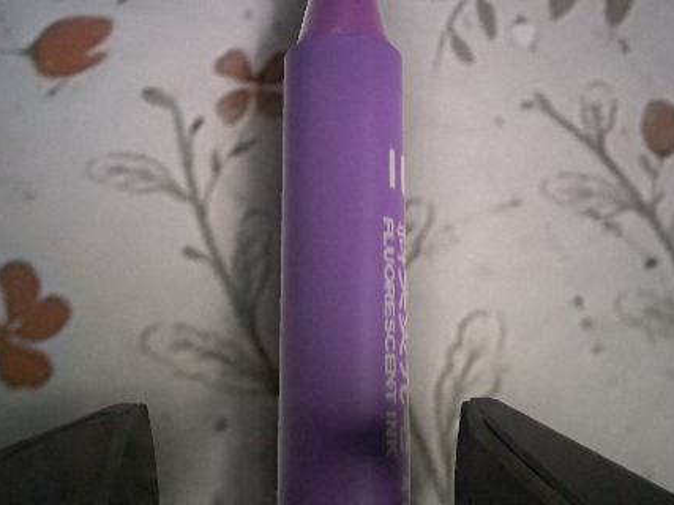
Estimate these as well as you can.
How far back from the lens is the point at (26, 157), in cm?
That's 9.3 cm.

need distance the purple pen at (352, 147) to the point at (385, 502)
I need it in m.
~0.038 m

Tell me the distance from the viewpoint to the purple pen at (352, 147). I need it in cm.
The camera is 7.6 cm from the purple pen at (352, 147).

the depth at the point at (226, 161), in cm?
Estimated at 9.2 cm.

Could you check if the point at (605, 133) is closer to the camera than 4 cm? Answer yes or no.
no

